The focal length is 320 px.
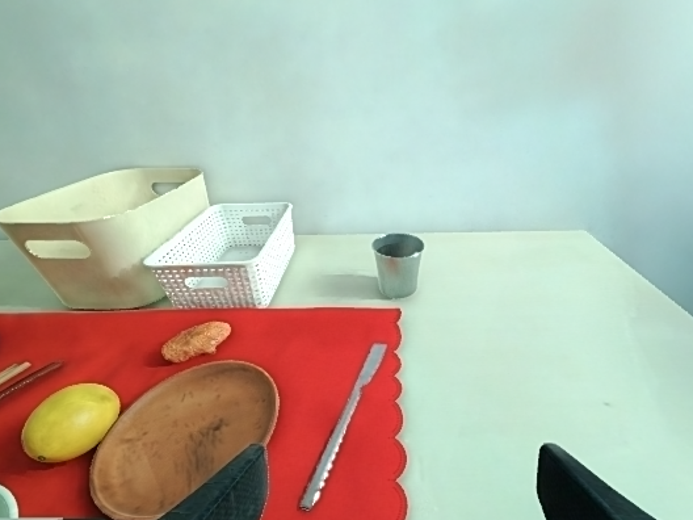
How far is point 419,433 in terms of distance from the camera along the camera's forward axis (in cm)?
29.6

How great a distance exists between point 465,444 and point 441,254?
1.171ft

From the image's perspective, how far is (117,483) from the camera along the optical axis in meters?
0.294

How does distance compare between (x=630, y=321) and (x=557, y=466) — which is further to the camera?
(x=630, y=321)

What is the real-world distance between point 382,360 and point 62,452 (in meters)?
0.285

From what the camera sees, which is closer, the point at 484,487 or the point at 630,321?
the point at 484,487

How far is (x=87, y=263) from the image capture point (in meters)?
0.478

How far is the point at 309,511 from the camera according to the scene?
0.252 m

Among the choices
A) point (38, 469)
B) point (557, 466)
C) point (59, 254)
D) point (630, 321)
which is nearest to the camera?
point (557, 466)

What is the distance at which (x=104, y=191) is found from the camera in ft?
2.098

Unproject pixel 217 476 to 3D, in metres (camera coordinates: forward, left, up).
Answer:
(0.105, 0.037, -0.067)

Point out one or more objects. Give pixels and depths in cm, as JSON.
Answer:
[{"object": "white basket", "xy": [234, 277], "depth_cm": 45.1}, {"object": "yellow lemon", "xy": [57, 431], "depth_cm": 30.2}, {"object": "cream bin", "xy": [108, 255], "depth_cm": 47.2}]

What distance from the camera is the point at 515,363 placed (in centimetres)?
34.7

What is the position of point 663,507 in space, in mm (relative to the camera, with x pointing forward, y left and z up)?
(211, -254, -198)

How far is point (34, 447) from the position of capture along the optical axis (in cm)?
29.9

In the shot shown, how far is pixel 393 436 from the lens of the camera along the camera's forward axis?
29.1 cm

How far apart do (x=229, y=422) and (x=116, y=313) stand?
0.248 metres

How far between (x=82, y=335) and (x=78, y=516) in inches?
9.22
